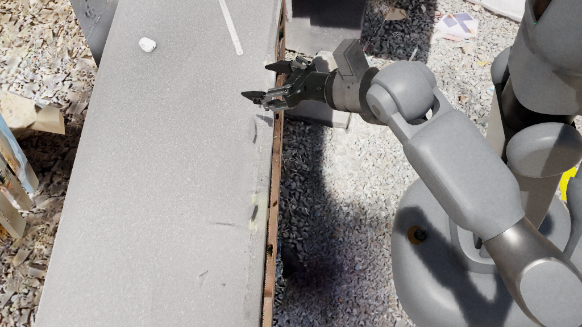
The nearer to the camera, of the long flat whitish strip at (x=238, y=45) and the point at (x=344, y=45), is the point at (x=344, y=45).
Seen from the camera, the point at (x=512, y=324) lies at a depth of 63.3 in.
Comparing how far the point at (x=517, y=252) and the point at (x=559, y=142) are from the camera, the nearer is the point at (x=517, y=252).
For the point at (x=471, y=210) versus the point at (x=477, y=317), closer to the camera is the point at (x=471, y=210).
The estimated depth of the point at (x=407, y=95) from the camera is 32.1 in.
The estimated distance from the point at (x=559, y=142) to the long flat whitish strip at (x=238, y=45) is 26.3 in.
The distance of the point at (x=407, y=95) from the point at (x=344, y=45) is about 4.8 in.
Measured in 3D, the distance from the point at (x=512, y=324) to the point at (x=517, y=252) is 37.5 in.
